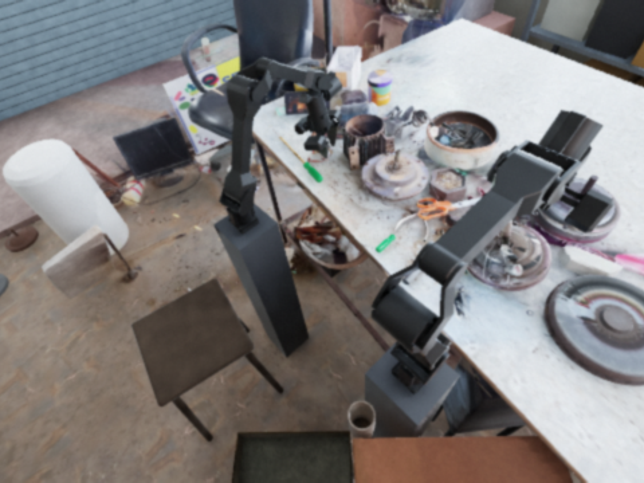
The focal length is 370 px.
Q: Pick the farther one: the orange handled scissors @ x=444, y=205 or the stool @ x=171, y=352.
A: the stool
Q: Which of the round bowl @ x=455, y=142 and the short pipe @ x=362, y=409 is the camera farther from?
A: the round bowl
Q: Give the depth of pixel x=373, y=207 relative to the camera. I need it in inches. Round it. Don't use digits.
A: forty-three inches
